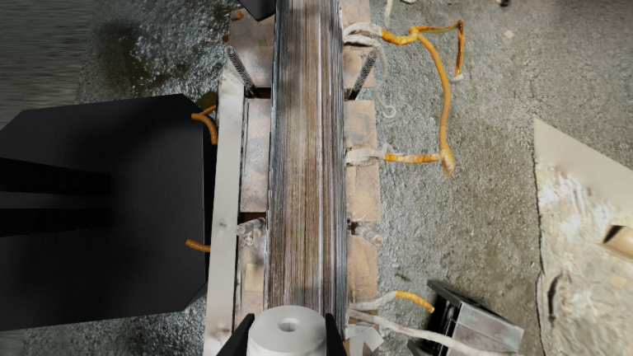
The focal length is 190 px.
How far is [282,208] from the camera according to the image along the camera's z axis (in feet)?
0.665

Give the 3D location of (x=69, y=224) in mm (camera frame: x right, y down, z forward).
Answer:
(-568, 107, 443)

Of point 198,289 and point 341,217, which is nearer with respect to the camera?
point 341,217

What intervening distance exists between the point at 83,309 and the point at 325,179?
0.744 meters

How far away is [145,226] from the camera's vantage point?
52.0 centimetres

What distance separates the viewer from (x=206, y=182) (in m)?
0.549

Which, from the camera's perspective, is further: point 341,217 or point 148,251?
point 148,251

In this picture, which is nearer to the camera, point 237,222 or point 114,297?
point 237,222

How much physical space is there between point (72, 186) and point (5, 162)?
107mm

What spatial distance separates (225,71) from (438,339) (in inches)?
18.18

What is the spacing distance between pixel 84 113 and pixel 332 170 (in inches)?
32.11

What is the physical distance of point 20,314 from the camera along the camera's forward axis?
0.490m

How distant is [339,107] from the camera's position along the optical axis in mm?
249

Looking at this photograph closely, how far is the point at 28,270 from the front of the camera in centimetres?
50.6

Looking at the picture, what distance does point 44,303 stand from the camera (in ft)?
1.617

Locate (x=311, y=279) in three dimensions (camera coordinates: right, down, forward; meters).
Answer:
(-0.005, 0.096, 0.182)

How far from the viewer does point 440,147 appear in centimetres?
25.4
